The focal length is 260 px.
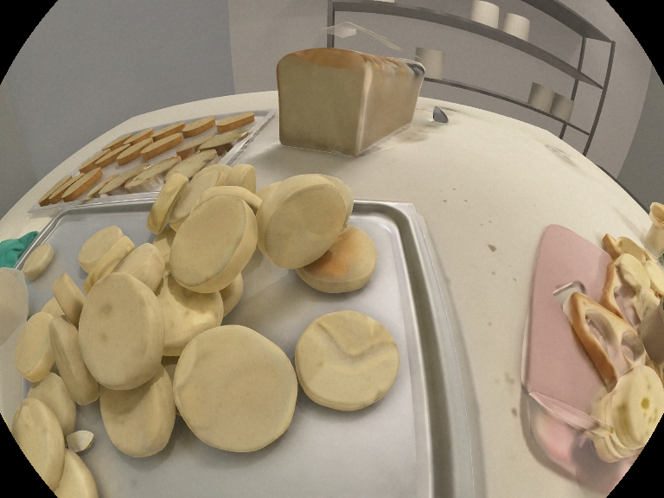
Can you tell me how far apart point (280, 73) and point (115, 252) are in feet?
0.880

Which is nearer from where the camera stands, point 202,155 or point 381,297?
point 381,297

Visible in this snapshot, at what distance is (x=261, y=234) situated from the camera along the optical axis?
11.9 cm

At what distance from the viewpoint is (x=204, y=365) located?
0.284 feet

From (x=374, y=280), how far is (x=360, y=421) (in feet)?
0.282

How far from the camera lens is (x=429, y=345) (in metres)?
0.117

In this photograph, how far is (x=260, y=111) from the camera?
0.462m

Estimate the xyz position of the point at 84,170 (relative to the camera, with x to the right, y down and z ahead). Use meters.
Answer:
(-0.496, -0.157, 0.321)

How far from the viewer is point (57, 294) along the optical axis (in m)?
0.075

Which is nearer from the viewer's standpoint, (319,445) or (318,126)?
(319,445)

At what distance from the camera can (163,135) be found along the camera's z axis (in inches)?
15.45

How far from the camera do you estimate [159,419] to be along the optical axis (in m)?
0.070

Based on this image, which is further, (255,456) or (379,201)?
(379,201)

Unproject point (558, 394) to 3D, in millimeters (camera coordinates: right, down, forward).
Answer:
(131, 84, 88)

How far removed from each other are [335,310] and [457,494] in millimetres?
116

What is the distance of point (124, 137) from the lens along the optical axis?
423mm

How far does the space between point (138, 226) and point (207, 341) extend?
0.183 m
